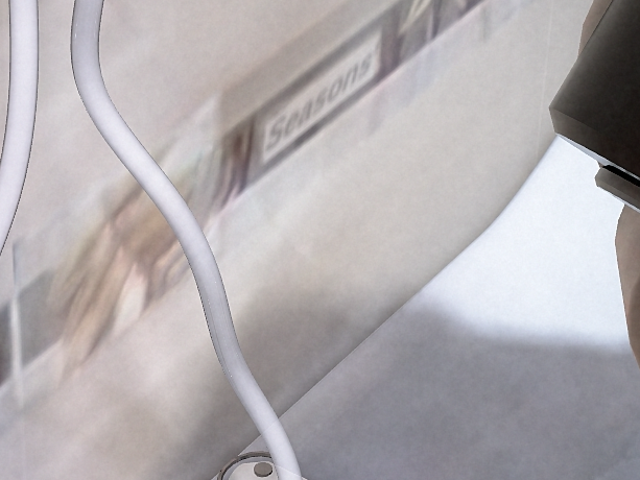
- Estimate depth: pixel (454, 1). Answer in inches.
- It's roughly 35.0 in from the lens.
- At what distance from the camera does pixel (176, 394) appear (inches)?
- Pixel (176, 394) sits about 32.5 in away.
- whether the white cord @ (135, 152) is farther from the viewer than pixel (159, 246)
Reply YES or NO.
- NO
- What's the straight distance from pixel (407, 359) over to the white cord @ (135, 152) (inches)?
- About 11.9 in apart.
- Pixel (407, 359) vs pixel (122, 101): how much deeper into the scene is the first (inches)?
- My estimate is 7.3 in.
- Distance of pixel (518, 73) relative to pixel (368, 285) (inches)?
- My estimate is 4.0 in.
